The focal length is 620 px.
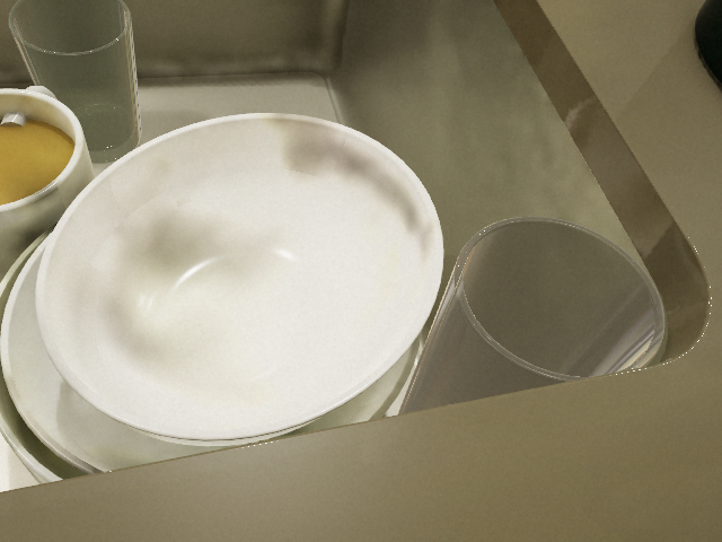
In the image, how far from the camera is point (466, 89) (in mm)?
309

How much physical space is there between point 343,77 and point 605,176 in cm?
34.0

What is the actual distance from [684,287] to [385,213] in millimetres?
137

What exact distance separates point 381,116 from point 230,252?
0.179 metres

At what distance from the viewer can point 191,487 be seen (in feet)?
0.398

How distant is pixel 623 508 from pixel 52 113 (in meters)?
0.331

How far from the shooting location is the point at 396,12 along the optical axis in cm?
38.5

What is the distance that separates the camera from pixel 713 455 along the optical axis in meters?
0.144

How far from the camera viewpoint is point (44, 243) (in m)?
0.287

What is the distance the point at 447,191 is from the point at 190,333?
0.159m

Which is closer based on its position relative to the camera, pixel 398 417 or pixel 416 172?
pixel 398 417

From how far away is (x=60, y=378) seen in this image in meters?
0.285

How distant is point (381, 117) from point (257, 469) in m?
0.345

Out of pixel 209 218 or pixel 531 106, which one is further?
pixel 209 218

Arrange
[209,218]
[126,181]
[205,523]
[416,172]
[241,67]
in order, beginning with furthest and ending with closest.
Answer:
1. [241,67]
2. [416,172]
3. [209,218]
4. [126,181]
5. [205,523]

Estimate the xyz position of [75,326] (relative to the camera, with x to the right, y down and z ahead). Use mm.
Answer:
(-117, 23, 250)

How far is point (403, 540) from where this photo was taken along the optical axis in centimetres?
12.3

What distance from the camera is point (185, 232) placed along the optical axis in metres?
0.303

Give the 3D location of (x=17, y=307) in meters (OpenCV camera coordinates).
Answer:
(-0.153, 0.016, 0.272)

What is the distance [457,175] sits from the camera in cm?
33.0

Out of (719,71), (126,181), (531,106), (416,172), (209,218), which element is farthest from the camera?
(416,172)

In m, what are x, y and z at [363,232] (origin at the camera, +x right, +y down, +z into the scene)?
(0.001, -0.019, 0.294)

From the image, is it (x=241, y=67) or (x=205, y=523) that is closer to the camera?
(x=205, y=523)
